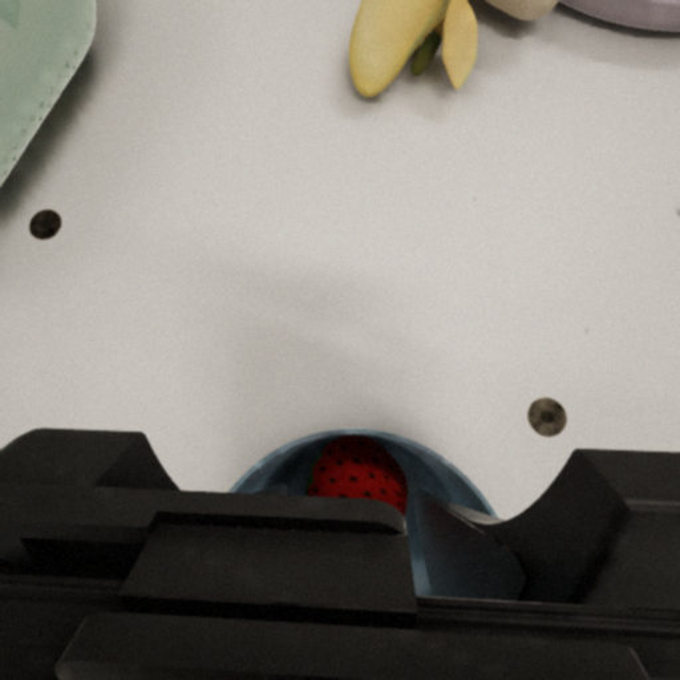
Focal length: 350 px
Depth of the surface at (636,25) from the viewer? Tell me briefly.
Answer: Approximately 0.210 meters.
i need the depth for the surface at (397,136)
Tell me briefly.
Answer: Roughly 0.209 meters from the viewpoint.
depth of the surface at (595,132)
Tell me briefly.
Answer: 0.205 meters.
Find the depth of the surface at (271,25). Tell me briefly.
Answer: The camera is 0.226 meters from the surface at (271,25).
What's the range from the camera to the surface at (558,198)? Tell me briefly.
Answer: It's about 0.199 meters away.
please estimate depth for the surface at (303,98)
Tell me briefly.
Answer: Around 0.216 meters.
Depth to the surface at (674,4), please. Tell me briefly.
Answer: Its depth is about 0.191 meters.
how far is it the surface at (271,25) to the surface at (674,4)
Tell me briefly.
Answer: Just about 0.233 meters.
